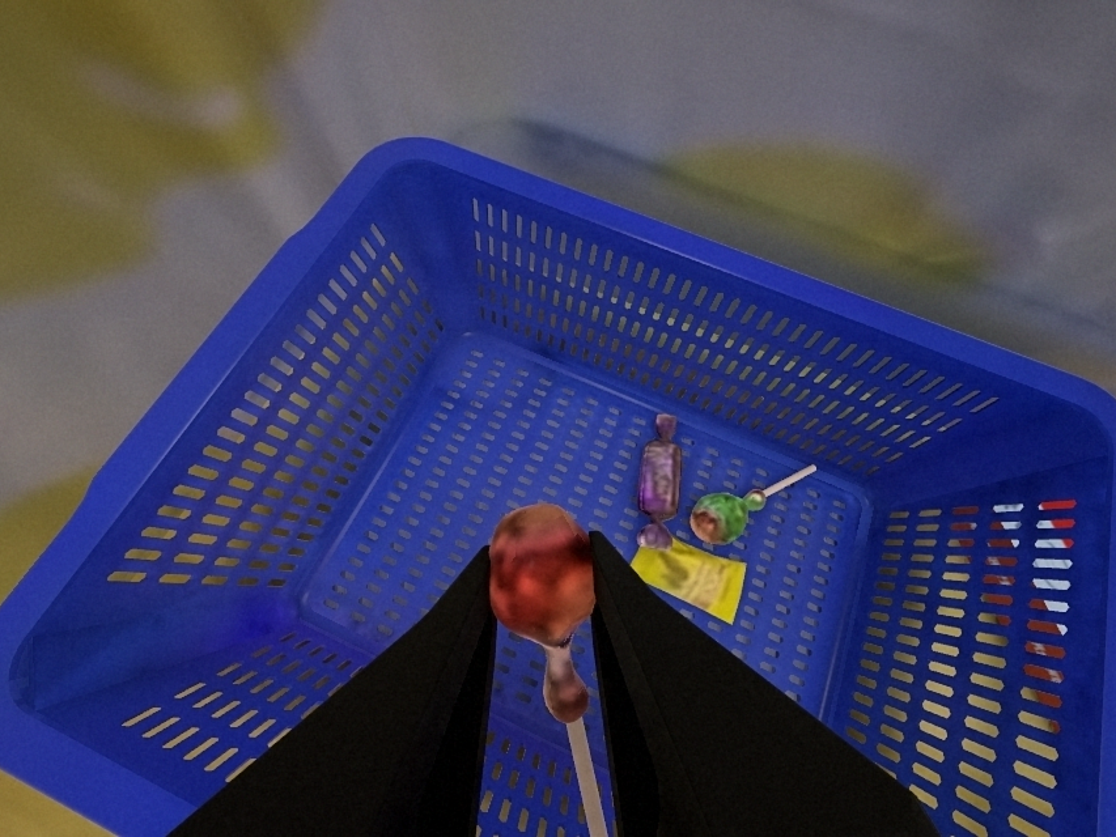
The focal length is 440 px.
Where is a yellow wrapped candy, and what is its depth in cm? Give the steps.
Position in the image: (677, 574)
Endpoints: (679, 598), (702, 550)
Apparent size = sqrt((702 - 679)**2 + (598 - 550)**2) = 53 px
True size ~ 2.9 cm
Depth = focal length * true size / apparent size = 440 * 2.9 / 53 = 24.1 cm
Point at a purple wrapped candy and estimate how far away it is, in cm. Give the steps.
Position in the image: (661, 485)
Endpoints: (653, 549), (666, 414)
Apparent size = sqrt((666 - 653)**2 + (549 - 414)**2) = 136 px
True size ~ 7.9 cm
Depth = focal length * true size / apparent size = 440 * 7.9 / 136 = 25.6 cm
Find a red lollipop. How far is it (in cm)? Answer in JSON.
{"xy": [550, 589], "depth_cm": 9.1}
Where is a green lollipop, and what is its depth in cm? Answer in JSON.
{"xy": [722, 514], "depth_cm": 23.6}
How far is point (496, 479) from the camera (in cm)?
26.0
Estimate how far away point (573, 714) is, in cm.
9.9
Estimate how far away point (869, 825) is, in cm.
3.5
